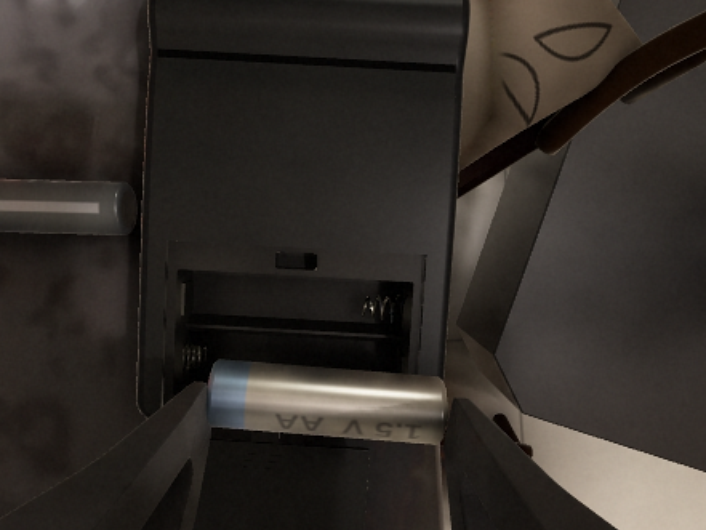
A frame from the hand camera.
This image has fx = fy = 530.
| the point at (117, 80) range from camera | 14 cm |
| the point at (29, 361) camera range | 15 cm |
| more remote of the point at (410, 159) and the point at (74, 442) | the point at (74, 442) |
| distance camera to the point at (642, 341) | 70 cm |
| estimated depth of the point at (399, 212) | 13 cm |
